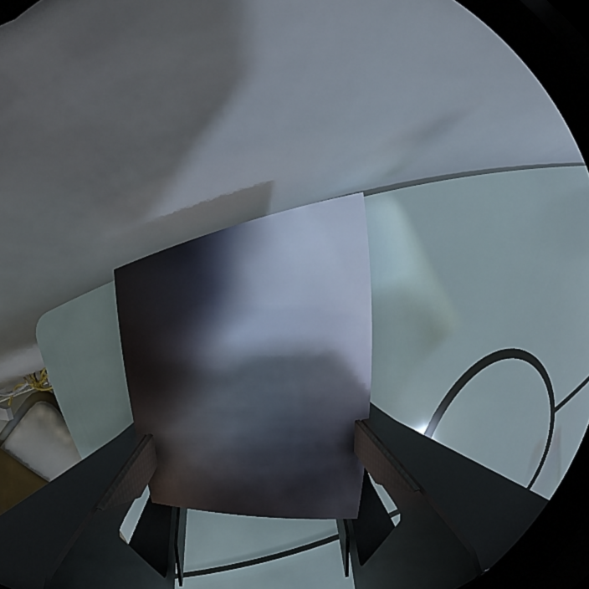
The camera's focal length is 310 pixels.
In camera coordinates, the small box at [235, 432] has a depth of 2.6 inches.
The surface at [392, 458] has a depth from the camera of 2.0 inches.
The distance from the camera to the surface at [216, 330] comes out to 2.6 inches.
